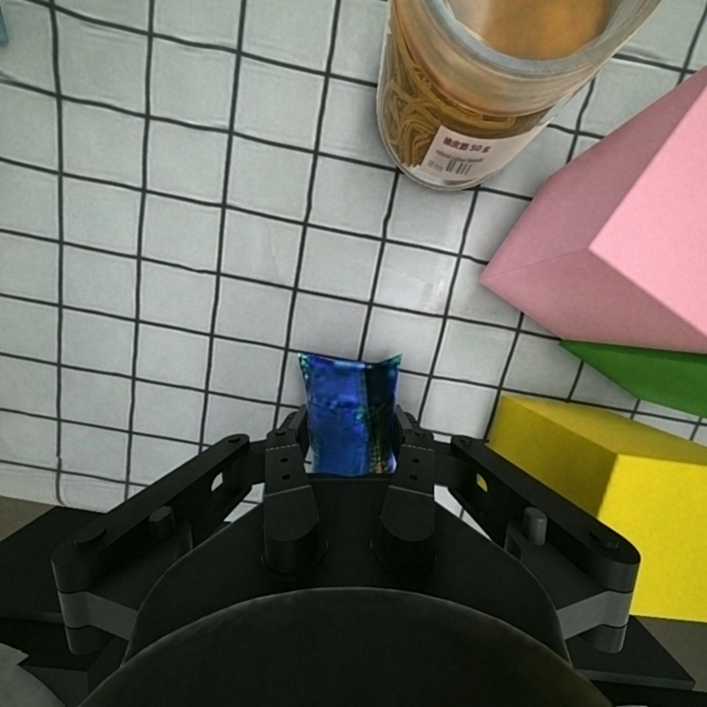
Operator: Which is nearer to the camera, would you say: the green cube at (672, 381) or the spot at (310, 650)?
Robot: The nearer one is the spot at (310, 650).
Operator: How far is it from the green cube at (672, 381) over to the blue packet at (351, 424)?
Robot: Roughly 6.1 inches in a straight line.
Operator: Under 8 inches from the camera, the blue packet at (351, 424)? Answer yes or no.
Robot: yes
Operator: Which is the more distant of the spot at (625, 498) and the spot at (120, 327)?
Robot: I'd go with the spot at (120, 327).
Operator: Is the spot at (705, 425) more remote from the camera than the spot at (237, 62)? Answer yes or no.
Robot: yes
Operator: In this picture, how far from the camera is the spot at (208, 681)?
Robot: Estimated at 0.7 inches.
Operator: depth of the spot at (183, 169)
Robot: About 5.3 inches.
